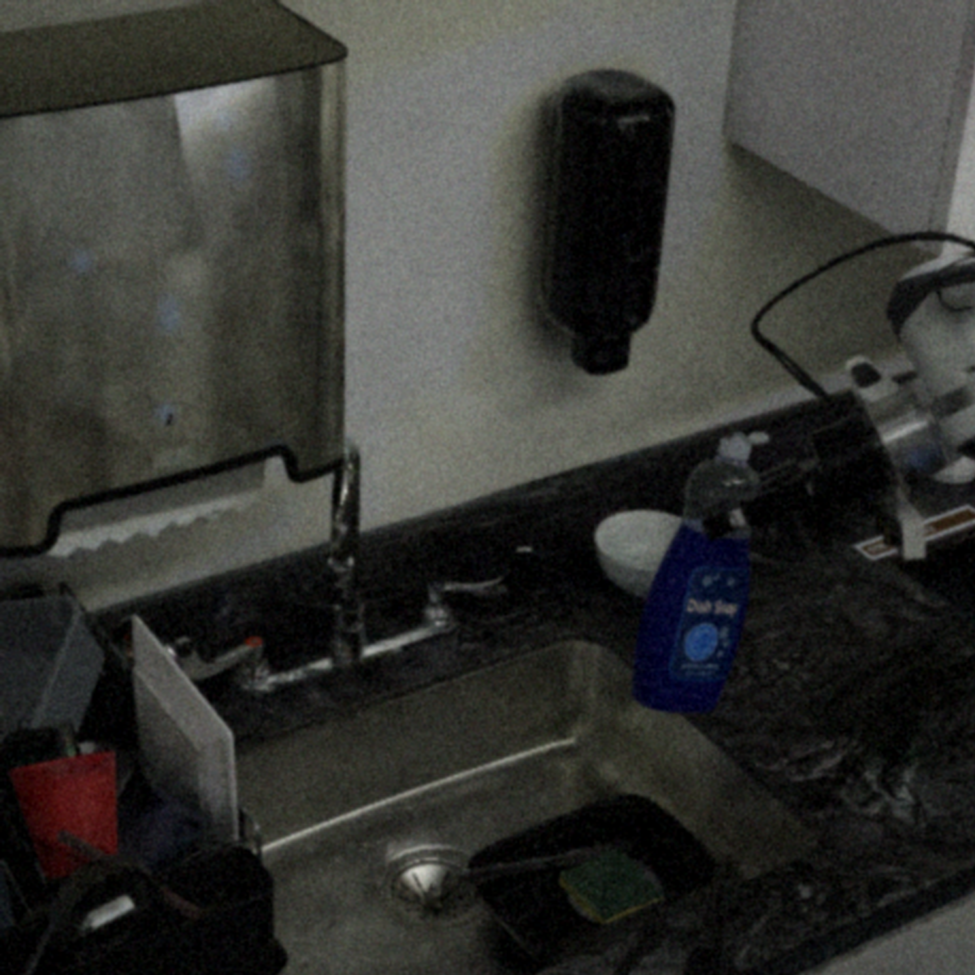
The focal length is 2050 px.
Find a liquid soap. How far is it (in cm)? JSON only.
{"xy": [688, 588], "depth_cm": 190.2}
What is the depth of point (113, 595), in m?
1.949
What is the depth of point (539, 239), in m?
2.029
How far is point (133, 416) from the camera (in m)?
1.607
